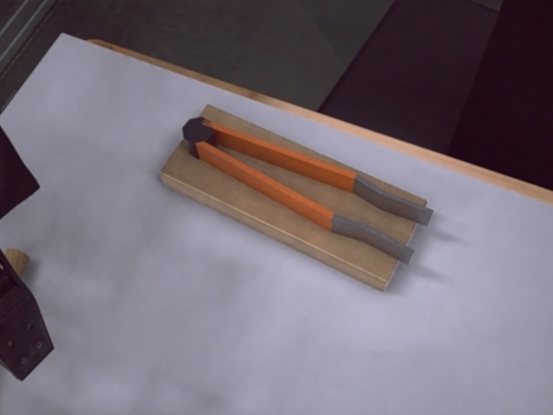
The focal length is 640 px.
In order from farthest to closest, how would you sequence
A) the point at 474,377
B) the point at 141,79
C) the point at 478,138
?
the point at 478,138, the point at 141,79, the point at 474,377

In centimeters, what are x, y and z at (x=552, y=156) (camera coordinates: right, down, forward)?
(33.0, -6.1, 76.7)

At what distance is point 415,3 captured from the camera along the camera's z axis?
1063mm

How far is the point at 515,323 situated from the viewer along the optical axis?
1.552 feet

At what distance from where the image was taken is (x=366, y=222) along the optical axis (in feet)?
1.60

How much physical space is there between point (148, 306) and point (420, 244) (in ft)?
0.71

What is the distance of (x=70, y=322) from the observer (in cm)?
48.9

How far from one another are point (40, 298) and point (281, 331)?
18.8 cm

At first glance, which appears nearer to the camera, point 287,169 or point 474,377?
point 474,377

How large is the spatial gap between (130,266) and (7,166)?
0.676 ft

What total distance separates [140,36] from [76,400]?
42.34 inches

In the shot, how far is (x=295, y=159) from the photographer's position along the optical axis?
0.49m

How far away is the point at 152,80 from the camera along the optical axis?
1.929 feet

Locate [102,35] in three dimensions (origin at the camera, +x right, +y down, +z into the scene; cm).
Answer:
(-37.7, -37.4, 140.4)

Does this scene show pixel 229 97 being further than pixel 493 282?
Yes

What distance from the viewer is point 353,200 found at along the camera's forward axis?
497mm

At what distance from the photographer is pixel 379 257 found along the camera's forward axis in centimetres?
47.5

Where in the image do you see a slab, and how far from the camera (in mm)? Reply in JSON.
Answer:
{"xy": [191, 186], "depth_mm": 509}
